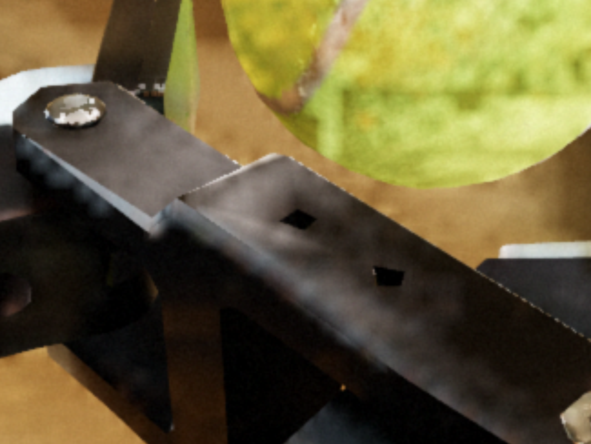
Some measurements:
closest to cam between the point at <99, 432> and the green tennis ball at <419, 0>? Answer: The green tennis ball at <419, 0>.
What's the depth to the point at <306, 175>? Answer: 9.9 centimetres.
How far does the point at <535, 246> lie from the point of view of this shot? Answer: 10.5 centimetres.
Is distance camera to the point at <235, 315> smaller than 7 centimetres? Yes or no? Answer: No.
Looking at this photo, would you say the point at <357, 48> is nearer to the camera than the point at <124, 437>? Yes or no? Answer: Yes.
From this vantage point, how far off is the point at <357, 159>? Answer: 18.2 centimetres.
